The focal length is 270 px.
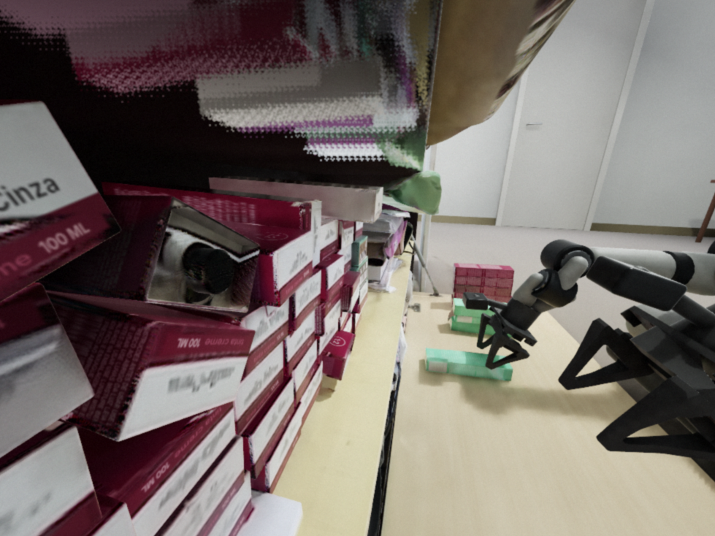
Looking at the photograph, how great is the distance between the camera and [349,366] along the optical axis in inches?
11.26

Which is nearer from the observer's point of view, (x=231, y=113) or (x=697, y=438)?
(x=231, y=113)

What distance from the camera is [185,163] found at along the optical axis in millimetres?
436

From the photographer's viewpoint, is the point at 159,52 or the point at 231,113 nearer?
the point at 159,52

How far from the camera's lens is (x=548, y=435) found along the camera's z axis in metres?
0.447

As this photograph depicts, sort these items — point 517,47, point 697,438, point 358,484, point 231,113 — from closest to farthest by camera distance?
point 517,47, point 231,113, point 358,484, point 697,438

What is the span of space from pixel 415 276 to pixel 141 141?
46.03 inches

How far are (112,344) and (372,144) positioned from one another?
20.8 cm

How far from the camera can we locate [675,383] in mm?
193

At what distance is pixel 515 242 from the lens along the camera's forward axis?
7.111ft

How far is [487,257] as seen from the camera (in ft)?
5.500

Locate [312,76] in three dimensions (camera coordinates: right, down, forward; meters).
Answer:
(-0.014, -0.060, 0.084)

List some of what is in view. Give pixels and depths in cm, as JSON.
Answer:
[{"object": "green box", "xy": [466, 364], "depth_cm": 57.8}, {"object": "dark magenta box", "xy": [494, 283], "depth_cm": 84.9}, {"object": "green plastic bag", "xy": [407, 192], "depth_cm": 53.5}]

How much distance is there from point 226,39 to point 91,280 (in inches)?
2.90

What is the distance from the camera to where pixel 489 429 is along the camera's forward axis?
1.507ft

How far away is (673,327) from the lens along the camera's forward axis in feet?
0.749

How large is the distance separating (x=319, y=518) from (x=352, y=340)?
0.135 meters

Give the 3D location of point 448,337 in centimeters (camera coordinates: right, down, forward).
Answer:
(24.6, 18.8, 73.1)
